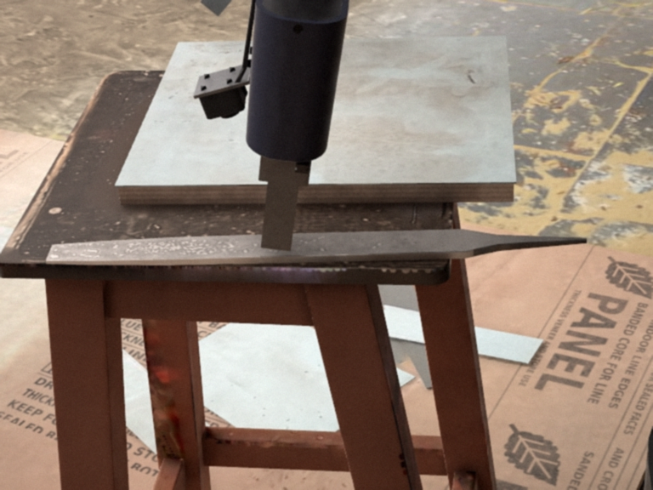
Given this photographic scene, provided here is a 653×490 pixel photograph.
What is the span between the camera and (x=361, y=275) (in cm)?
84.0

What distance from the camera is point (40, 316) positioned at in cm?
166.3

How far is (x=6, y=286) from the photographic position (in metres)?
1.726

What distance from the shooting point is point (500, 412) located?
1455mm

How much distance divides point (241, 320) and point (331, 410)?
58.9 centimetres

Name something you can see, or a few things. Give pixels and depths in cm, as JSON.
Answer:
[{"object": "long white strip", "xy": [500, 343], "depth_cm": 155.4}, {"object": "grey steel flat file", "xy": [302, 245], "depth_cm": 85.4}, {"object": "brown wooden stool", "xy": [122, 97], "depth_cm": 107.0}]

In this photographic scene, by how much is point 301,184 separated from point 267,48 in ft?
0.423

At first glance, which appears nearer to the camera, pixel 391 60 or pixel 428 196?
pixel 428 196

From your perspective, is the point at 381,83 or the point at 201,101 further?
the point at 381,83

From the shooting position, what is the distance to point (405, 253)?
33.05 inches

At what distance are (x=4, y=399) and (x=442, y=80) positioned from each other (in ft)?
2.418

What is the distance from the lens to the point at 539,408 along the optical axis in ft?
4.776

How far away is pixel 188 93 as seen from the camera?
1.032 meters

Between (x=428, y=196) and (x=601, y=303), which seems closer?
(x=428, y=196)

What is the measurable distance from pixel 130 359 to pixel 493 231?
20.25 inches

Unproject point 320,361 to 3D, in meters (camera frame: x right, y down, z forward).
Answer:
(-0.007, 0.134, 1.547)

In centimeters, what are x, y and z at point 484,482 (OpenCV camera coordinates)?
(14.6, 22.1, 125.5)

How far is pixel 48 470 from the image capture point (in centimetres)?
142.0
